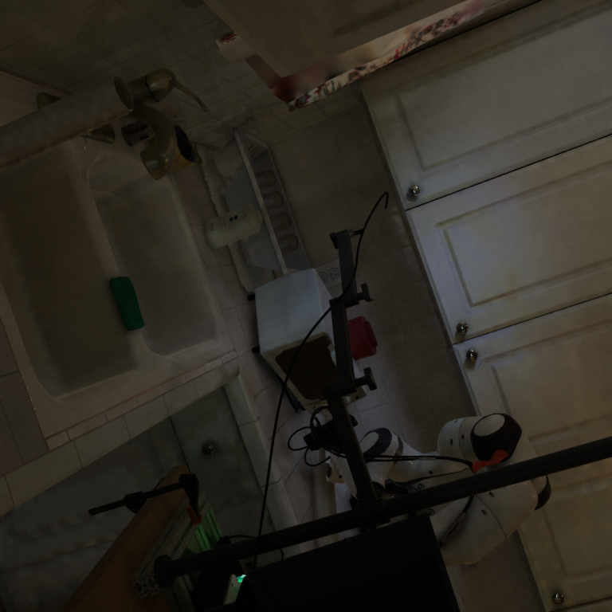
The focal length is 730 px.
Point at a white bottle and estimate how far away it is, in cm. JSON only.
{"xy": [226, 224], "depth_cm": 182.7}
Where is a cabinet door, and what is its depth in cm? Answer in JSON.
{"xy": [477, 285], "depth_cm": 191.8}
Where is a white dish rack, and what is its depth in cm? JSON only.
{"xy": [244, 184], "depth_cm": 201.6}
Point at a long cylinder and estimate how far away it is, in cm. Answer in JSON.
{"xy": [37, 133], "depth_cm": 84.0}
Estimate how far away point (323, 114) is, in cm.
220.4
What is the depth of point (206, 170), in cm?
202.1
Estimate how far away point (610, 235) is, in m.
1.841
